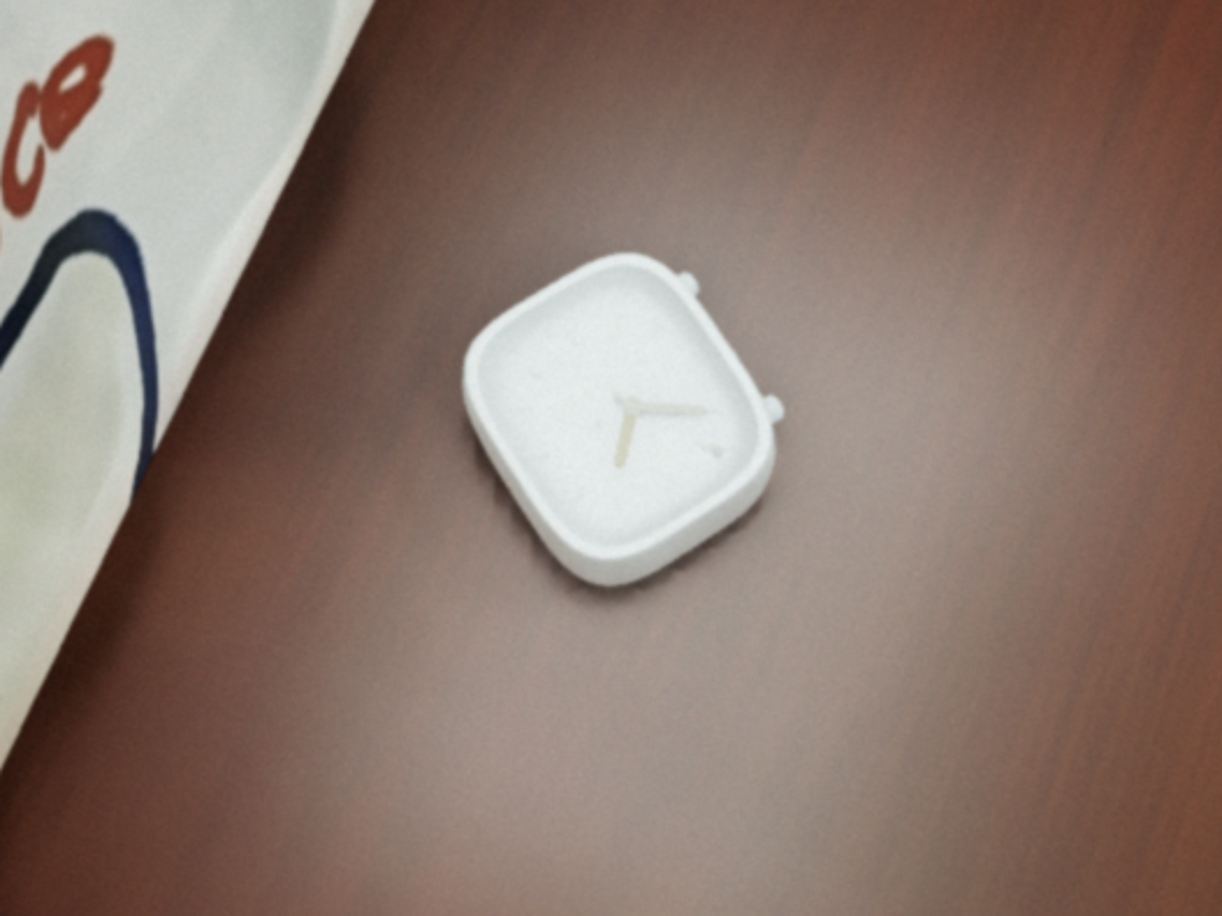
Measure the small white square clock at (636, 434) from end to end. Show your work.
True size ≈ 9.5 cm
Opposite edges: (540, 290), (706, 539)
Size in the image = sqrt((706 - 540)^2 + (539 - 290)^2) = 299 px
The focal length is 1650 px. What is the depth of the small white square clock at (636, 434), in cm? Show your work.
Distance = focal length * true size / size in the image = 1650 * 9.5 / 299 = 52.4 cm
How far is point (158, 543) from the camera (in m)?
0.534
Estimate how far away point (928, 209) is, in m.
0.581
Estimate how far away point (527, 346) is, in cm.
52.7
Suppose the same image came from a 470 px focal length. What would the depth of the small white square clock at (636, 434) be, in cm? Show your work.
Distance = focal length * true size / size in the image = 470 * 9.5 / 299 = 14.9 cm
